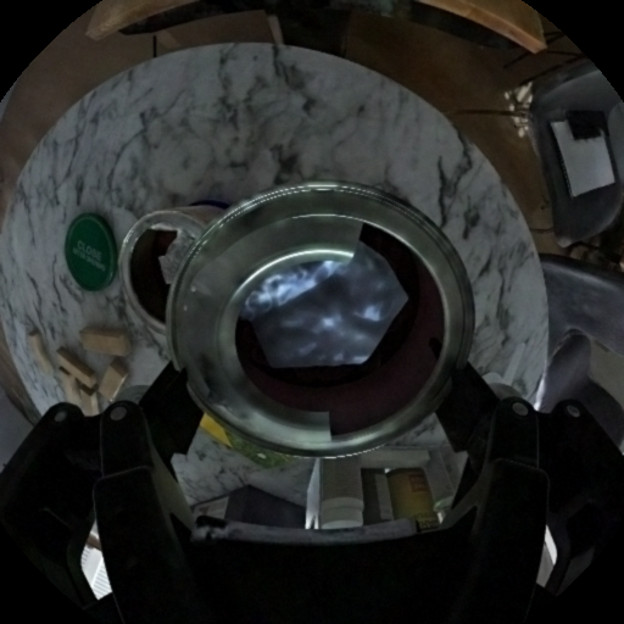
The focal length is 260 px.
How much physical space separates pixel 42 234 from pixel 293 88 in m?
0.336

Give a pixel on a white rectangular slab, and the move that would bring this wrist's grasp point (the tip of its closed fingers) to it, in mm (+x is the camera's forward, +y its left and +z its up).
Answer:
(573, 179), offset (251, -664, 351)

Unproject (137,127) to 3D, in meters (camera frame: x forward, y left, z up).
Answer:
(0.152, 0.156, 0.165)

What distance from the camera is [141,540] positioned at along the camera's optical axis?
0.062 feet

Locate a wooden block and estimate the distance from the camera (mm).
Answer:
(105, 389), 258 mm

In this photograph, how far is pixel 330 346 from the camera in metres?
0.079

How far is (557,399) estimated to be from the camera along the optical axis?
0.680m

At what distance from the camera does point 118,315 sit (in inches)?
9.02

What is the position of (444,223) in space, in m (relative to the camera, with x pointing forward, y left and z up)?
(0.187, -0.109, 0.073)

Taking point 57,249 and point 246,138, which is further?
point 57,249

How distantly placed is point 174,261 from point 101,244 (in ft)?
0.440

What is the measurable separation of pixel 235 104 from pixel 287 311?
7.36 inches

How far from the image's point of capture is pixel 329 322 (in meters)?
0.072

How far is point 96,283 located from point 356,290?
0.282 meters

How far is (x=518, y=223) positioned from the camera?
0.590ft

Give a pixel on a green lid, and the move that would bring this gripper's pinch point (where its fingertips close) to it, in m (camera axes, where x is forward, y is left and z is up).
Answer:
(94,234), offset (0.087, 0.221, 0.091)

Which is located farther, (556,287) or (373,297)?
(556,287)

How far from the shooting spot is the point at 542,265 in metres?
0.425

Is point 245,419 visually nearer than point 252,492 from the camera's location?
Yes

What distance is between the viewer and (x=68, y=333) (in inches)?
9.60
